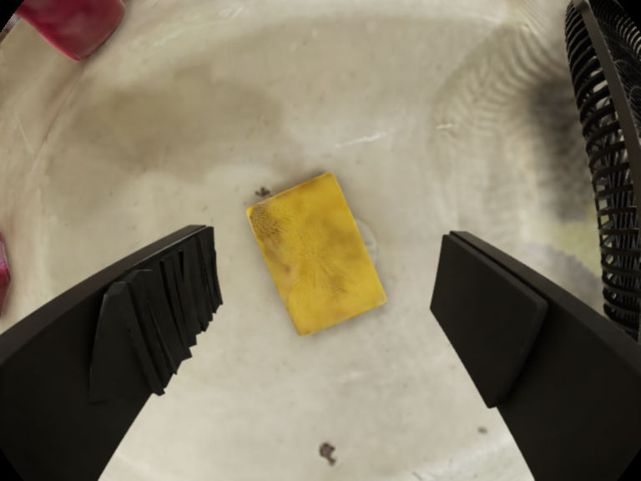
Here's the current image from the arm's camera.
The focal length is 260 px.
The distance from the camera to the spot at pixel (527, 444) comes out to 2.7 centimeters.
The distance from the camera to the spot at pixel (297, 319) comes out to 18.8 centimeters.
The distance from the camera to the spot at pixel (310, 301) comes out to 18.8 centimeters.
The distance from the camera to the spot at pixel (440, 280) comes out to 7.6 centimeters.
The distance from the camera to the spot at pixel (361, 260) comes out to 18.8 centimeters.
